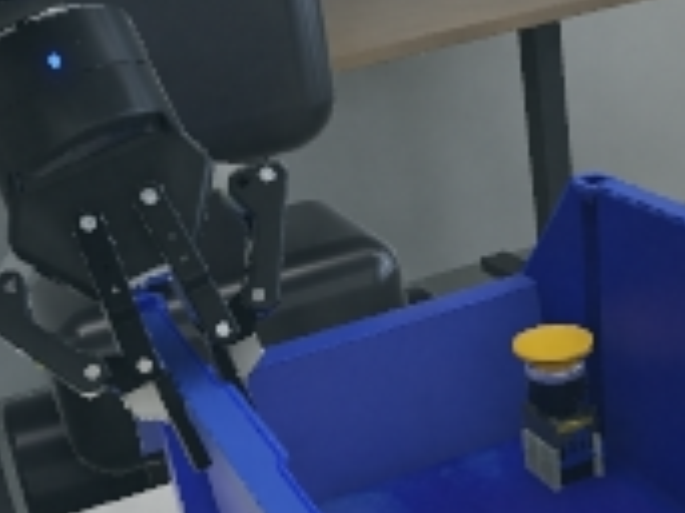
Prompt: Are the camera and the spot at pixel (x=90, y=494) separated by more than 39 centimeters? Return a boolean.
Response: true

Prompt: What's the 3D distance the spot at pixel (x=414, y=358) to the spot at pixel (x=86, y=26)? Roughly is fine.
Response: approximately 28 centimeters

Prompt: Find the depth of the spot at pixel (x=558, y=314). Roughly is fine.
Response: approximately 66 centimeters

